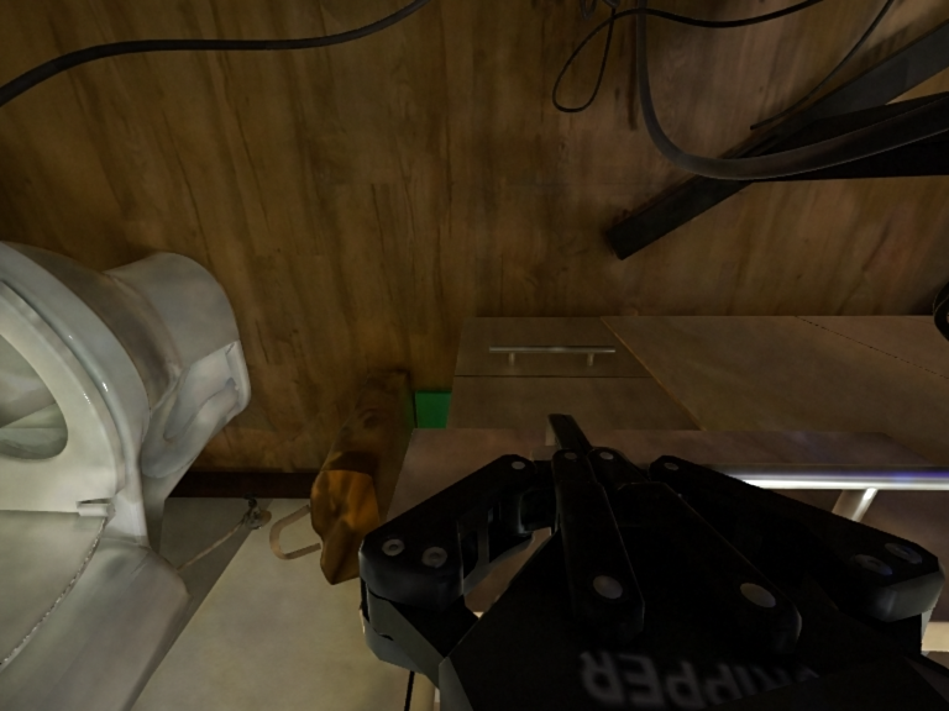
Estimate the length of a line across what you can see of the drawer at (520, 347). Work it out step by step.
Physical span: about 29.8 cm
Opposite edges: (459, 347), (626, 347)
Span in the image = 626 - 459 = 167 px
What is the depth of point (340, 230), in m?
0.838
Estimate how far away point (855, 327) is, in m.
0.729
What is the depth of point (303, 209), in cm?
82.2
